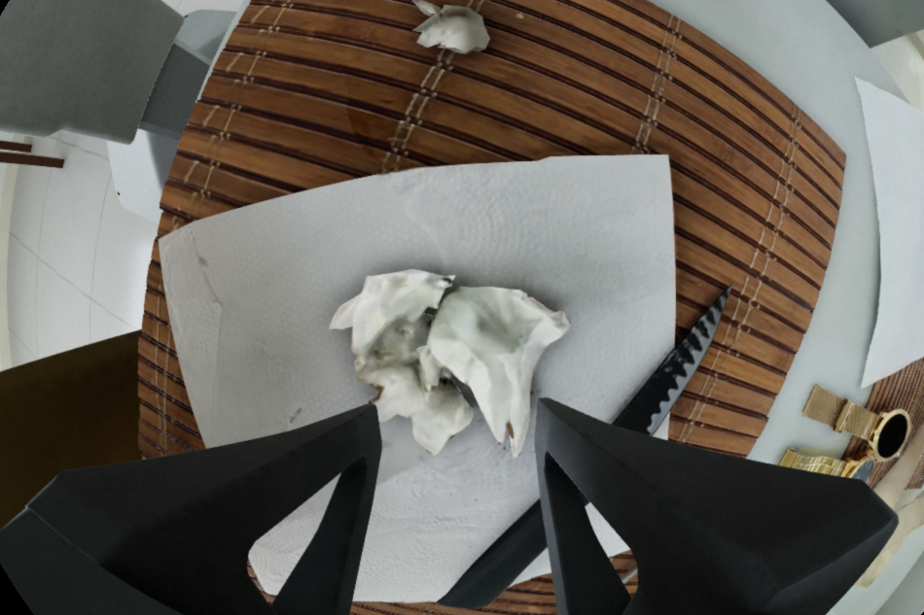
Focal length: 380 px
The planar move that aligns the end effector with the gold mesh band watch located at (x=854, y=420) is 27.2 centimetres right and 7.3 centimetres down.
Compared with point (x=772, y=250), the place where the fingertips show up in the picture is lower.
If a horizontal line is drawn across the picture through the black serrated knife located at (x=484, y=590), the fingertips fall above it.
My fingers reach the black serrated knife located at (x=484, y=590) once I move 0.9 centimetres right, 11.5 centimetres down and 1.9 centimetres forward.
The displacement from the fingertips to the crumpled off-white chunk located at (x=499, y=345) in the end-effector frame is 1.3 centimetres right, 0.8 centimetres up and 3.3 centimetres forward.
